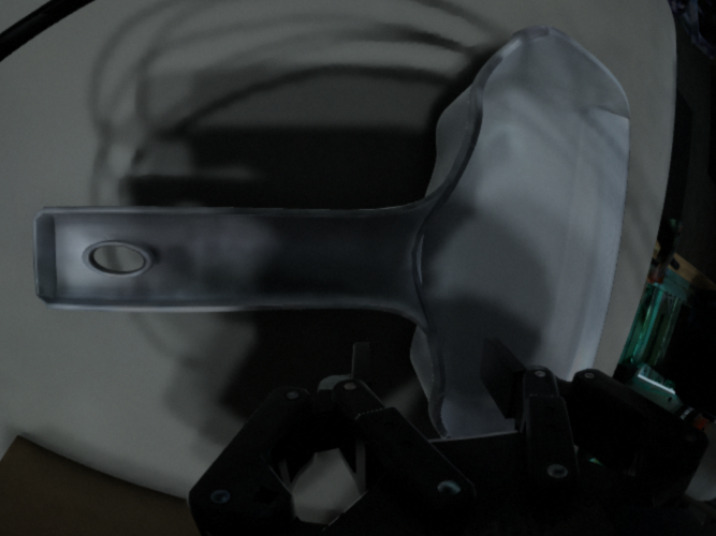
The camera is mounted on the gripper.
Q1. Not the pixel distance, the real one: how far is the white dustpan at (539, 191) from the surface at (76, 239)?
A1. 0.232m

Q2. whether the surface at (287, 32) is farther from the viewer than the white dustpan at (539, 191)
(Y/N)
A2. N

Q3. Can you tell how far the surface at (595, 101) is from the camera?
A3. 0.198m

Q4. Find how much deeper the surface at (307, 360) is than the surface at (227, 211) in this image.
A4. 0.089m

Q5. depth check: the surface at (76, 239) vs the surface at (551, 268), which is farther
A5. the surface at (551, 268)

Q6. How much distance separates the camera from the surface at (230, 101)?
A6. 0.146m

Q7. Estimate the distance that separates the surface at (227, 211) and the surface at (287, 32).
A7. 0.108m

